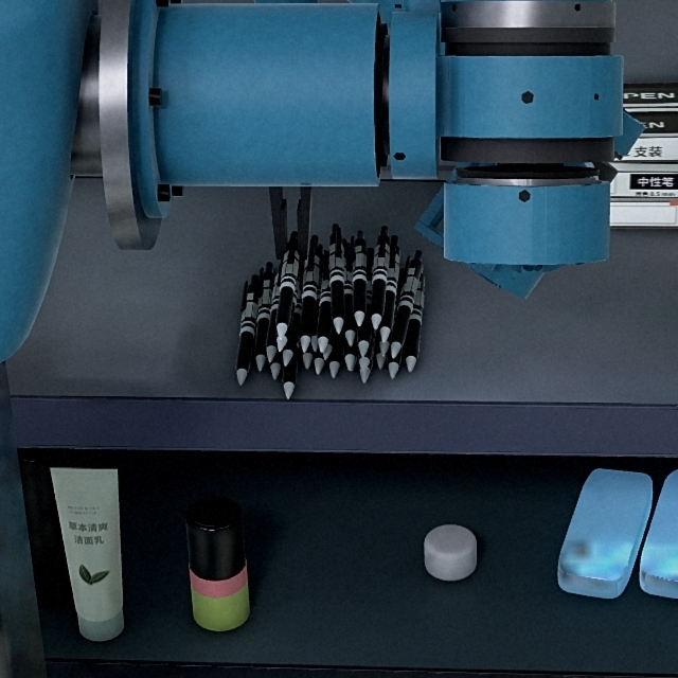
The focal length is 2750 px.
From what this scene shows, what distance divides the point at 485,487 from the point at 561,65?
95.7 centimetres

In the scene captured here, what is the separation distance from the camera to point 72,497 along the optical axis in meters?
2.185

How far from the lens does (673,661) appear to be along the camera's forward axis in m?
2.215

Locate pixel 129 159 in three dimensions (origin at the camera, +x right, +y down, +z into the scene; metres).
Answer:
(-0.112, -0.097, 1.478)

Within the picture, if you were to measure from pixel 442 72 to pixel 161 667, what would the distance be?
85.9cm

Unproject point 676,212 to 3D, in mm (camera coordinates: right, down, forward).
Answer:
(273, -102, 2222)

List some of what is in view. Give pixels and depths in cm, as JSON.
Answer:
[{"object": "black pen", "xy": [283, 313], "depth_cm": 204.6}, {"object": "black green bottle", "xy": [221, 573], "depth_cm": 222.4}, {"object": "light blue box", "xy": [598, 530], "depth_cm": 230.5}, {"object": "grey jar", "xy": [443, 558], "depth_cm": 228.7}]

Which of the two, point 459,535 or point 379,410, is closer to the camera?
point 379,410

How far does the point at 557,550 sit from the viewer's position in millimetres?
2331

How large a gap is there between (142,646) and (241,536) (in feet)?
0.418

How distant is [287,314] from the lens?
2.047 m

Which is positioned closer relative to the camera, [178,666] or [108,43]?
[108,43]

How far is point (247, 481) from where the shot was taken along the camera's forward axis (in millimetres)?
2421

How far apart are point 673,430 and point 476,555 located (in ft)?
1.023

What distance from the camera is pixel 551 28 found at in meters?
1.488

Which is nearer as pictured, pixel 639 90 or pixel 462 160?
pixel 462 160

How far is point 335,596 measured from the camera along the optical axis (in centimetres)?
229.3

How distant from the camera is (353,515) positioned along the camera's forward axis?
7.802ft
